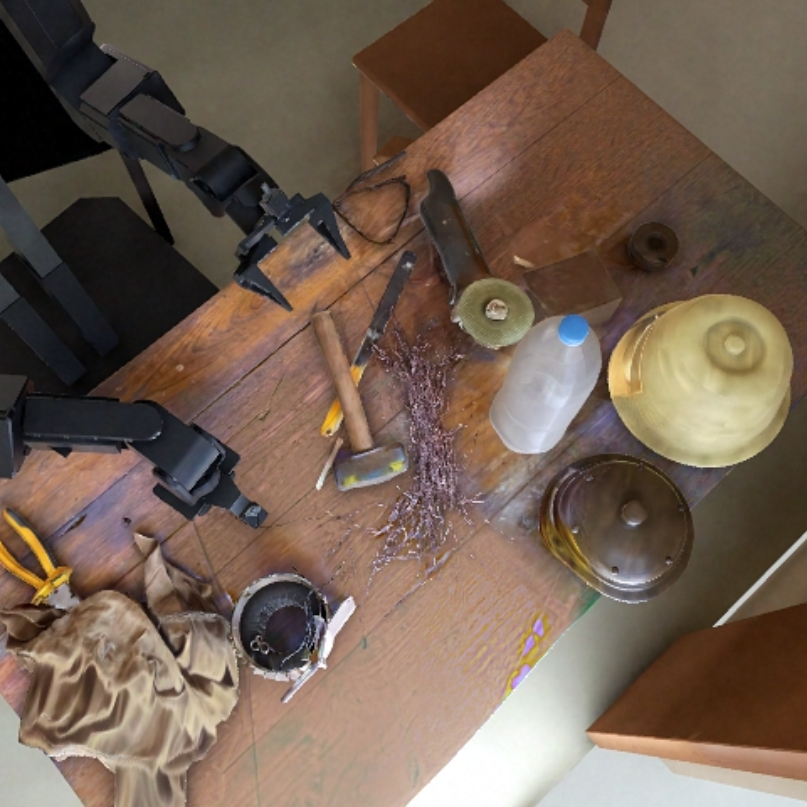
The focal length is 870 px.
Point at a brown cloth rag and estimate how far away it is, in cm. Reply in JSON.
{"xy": [187, 671], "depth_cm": 108.6}
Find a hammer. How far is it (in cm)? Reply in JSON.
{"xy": [345, 471], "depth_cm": 117.6}
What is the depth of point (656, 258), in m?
1.298
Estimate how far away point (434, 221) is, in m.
1.282
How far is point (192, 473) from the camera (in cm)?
100.6
